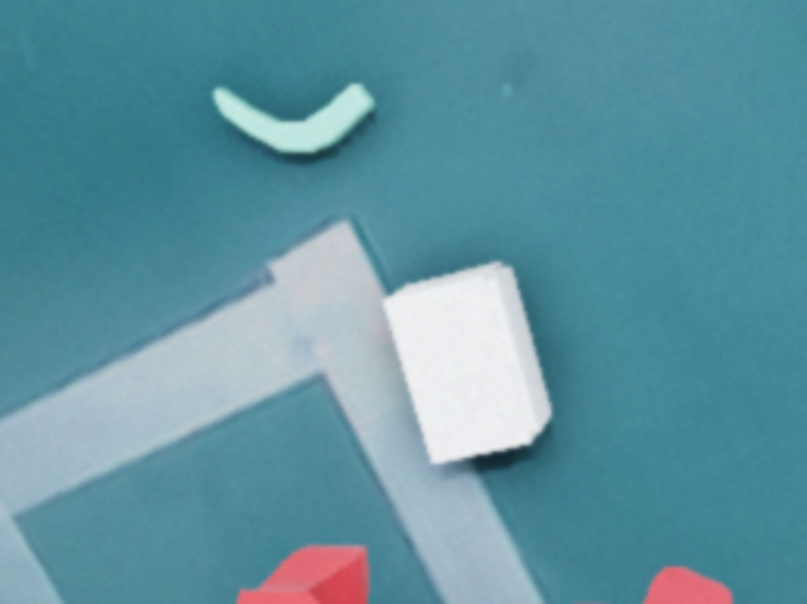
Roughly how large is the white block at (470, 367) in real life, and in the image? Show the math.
Physical span: about 3.3 cm
Edge pixels: (445, 277), (493, 450)
Span in pixels = sqrt((493 - 445)^2 + (450 - 277)^2) = 180 px
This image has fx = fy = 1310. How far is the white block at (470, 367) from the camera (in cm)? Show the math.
Depth = focal length * physical span / span in pixels = 1310 * 3.3 / 180 = 24.0 cm
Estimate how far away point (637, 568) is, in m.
0.257
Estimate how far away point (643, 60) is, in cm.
22.8
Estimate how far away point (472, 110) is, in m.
0.237
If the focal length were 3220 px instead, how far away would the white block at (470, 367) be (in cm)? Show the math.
Depth = focal length * physical span / span in pixels = 3220 * 3.3 / 180 = 59.0 cm
